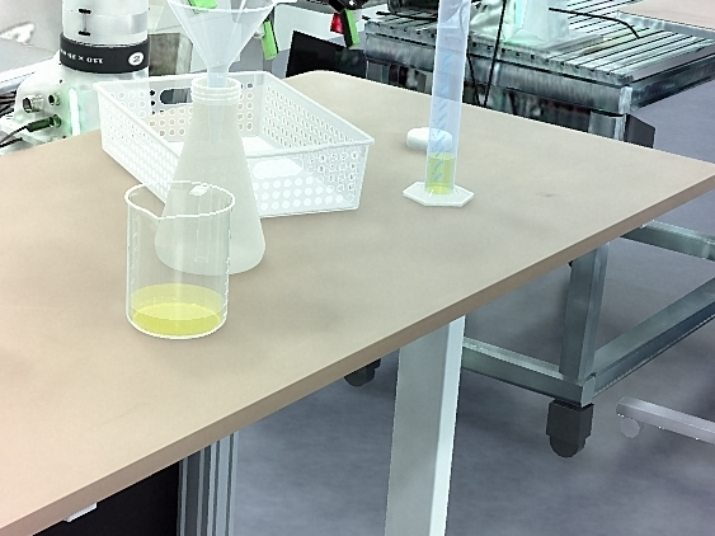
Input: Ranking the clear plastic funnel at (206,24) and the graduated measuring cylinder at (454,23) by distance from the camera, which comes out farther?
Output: The graduated measuring cylinder is farther.
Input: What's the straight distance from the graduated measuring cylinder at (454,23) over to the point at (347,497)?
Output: I get 4.9 ft.
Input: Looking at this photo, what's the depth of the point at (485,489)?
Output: 10.6 ft from the camera.
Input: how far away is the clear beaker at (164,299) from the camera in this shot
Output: Depth: 4.8 ft.
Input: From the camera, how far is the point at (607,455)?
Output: It's 11.1 ft away.
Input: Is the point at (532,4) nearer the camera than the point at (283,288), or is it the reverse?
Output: I'd say the point at (283,288).
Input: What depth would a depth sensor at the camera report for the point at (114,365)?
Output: Somewhere near 4.7 ft.
